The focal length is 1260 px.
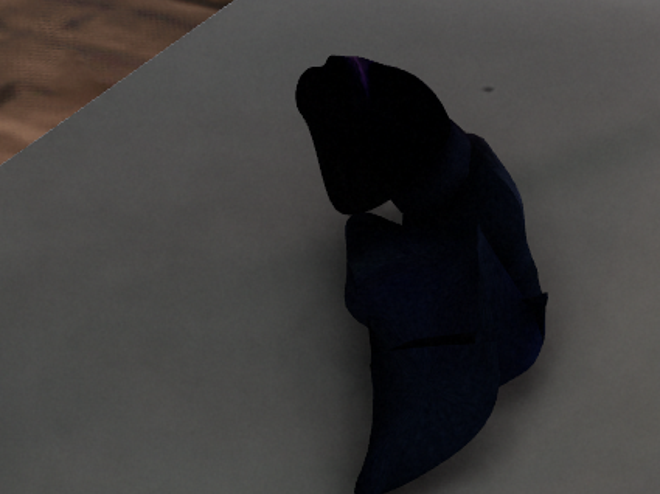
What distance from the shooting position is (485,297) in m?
0.41

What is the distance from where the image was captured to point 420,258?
0.45 metres

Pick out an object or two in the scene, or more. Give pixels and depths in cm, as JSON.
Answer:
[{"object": "dark blue cloth", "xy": [454, 274], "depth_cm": 42.8}]

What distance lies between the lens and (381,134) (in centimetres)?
45.3

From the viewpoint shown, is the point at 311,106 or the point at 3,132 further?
the point at 3,132

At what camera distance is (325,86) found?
0.49m

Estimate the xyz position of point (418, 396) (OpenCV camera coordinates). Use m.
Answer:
(0.027, 0.047, 0.395)

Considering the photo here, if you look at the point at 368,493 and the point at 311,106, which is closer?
the point at 368,493

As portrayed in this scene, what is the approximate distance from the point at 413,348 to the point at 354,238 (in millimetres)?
84

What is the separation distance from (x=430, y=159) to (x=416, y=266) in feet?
0.12

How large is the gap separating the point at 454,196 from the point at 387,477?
0.434ft

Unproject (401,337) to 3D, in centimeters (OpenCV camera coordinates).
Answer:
(2.3, 2.9, 40.2)

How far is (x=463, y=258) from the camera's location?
17.22 inches

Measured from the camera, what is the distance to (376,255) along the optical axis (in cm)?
46.2

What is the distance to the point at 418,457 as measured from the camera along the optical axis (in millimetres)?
394

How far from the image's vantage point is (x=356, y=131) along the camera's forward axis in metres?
0.47
